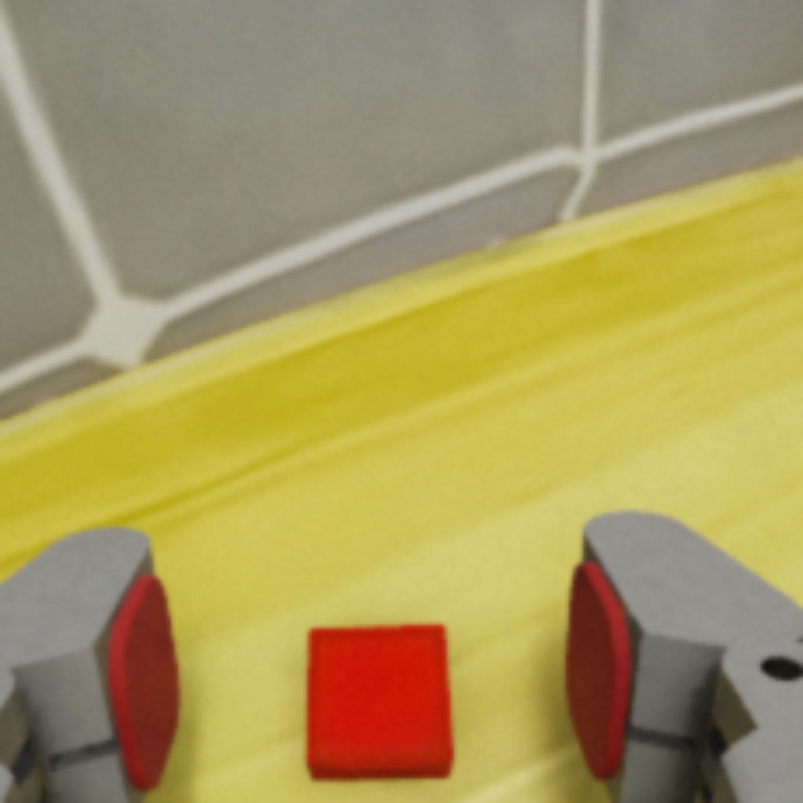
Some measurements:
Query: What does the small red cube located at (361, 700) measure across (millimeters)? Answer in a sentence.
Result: The small red cube located at (361, 700) is approximately 28 millimetres in width.
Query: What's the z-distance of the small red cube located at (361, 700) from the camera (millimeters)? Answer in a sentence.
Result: The depth of the small red cube located at (361, 700) is 170 millimetres.
